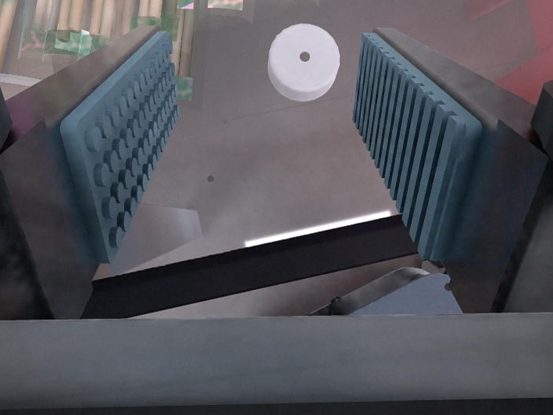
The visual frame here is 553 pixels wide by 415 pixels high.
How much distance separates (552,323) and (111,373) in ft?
0.077

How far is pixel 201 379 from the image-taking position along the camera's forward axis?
2.1cm

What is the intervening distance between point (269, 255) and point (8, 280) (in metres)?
0.128

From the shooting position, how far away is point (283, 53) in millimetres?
176

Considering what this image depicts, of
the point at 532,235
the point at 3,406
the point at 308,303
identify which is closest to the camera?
the point at 3,406

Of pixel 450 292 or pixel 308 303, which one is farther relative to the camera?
pixel 308 303

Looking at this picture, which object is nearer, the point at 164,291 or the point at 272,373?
the point at 272,373

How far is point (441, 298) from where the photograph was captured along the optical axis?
700mm

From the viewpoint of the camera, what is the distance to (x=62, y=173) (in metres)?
0.051

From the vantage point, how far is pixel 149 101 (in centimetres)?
8.0

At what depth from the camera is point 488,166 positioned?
0.051 meters

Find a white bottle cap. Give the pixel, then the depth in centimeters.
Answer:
(301,37), 17.6 centimeters

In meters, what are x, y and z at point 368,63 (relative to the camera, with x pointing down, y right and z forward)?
(-0.032, 0.021, 0.096)

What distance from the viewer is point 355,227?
0.571 feet

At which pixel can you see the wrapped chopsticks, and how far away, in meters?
(185, 30), 0.178 meters

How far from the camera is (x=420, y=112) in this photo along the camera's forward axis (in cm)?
6.5

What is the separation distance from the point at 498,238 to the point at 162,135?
0.069 meters

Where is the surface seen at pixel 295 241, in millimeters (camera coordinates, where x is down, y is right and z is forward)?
(14, 8, 173)
